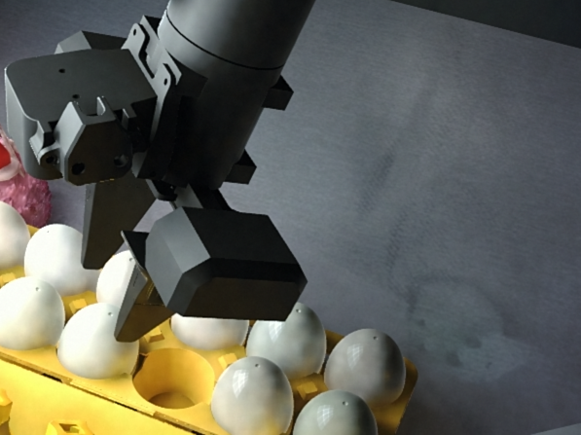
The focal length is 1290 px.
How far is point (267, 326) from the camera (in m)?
0.653
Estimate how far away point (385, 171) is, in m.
0.840
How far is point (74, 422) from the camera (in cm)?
60.0
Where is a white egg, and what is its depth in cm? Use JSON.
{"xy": [249, 393], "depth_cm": 61.4}
